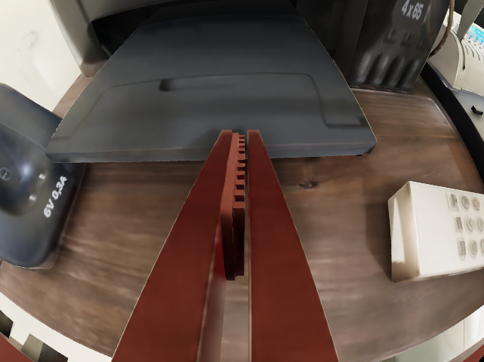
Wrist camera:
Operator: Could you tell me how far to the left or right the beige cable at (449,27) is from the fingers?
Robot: 17.0 cm to the right
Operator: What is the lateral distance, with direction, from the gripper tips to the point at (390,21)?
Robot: 11.3 cm to the right
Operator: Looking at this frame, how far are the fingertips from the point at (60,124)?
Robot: 11.0 cm
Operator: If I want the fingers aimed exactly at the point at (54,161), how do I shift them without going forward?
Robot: 10.3 cm to the left; 0.8 cm down
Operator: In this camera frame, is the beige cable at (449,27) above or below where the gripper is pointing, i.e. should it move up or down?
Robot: Up
